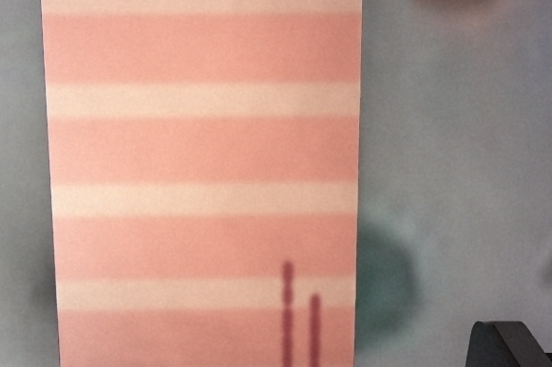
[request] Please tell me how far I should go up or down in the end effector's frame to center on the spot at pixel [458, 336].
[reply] Go 0.6 inches down.
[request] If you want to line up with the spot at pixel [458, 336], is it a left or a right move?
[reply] Right, no doubt.
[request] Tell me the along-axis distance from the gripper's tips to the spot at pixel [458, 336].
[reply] 0.9 inches.
